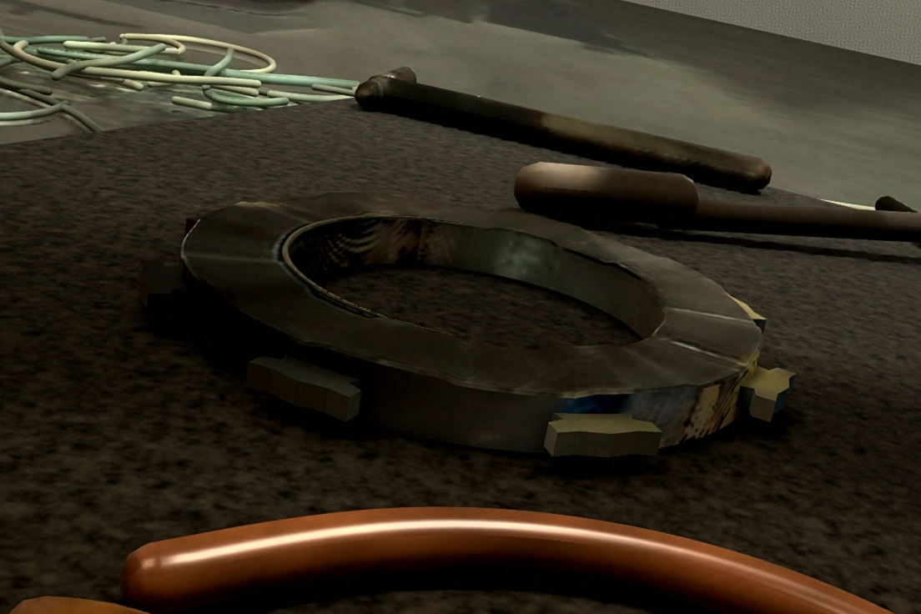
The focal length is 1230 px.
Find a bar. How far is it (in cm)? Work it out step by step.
Position in the image: (395, 93)
Opposite edges: (363, 82), (771, 169)
Apparent size = sqrt((771 - 363)^2 + (169 - 82)^2) = 417 px
Physical size: about 14.9 cm
Depth = focal length * physical size / apparent size = 1230 * 14.9 / 417 = 43.9 cm
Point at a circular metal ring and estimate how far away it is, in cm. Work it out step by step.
Position in the image: (266, 306)
Opposite edges: (136, 279), (757, 364)
Apparent size = sqrt((757 - 136)^2 + (364 - 279)^2) = 627 px
Physical size: about 11.0 cm
Depth = focal length * physical size / apparent size = 1230 * 11.0 / 627 = 21.6 cm
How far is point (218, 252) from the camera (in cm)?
22.7
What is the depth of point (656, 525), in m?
0.178
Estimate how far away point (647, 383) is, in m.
0.200
